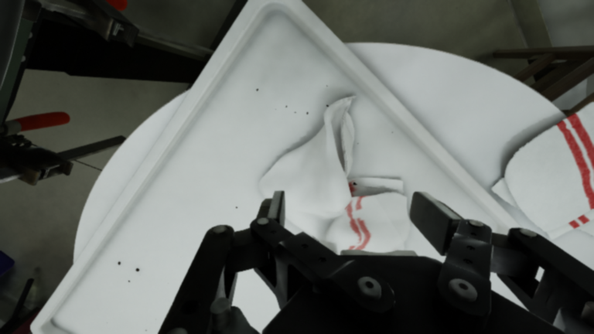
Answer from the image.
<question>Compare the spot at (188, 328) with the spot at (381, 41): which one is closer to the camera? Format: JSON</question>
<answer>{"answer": "spot at (188, 328)"}</answer>
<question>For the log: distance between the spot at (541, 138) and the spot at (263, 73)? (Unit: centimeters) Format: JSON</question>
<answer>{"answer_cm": 34.1}</answer>
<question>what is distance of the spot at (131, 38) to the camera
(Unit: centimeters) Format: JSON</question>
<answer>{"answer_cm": 26.3}</answer>
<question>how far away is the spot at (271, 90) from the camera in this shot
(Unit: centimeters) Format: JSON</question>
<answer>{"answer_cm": 27.7}</answer>
